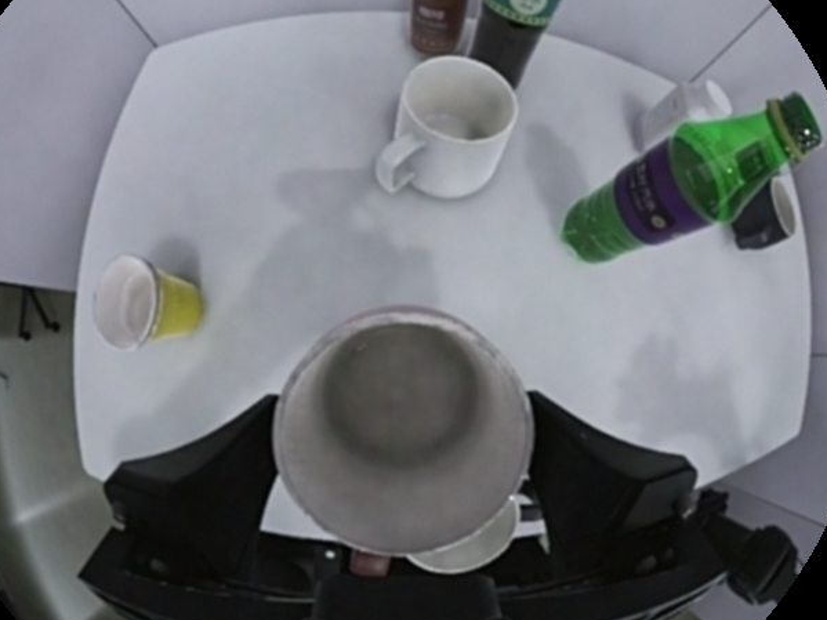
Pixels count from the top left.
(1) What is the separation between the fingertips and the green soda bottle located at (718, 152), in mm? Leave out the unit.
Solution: 195
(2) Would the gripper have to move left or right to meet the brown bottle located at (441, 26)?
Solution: right
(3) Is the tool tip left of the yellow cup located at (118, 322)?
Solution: no
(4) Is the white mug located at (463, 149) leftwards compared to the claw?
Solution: no
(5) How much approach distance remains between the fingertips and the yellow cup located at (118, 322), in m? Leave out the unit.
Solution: 0.095
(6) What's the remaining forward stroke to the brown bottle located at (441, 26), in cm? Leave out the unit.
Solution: 20.6
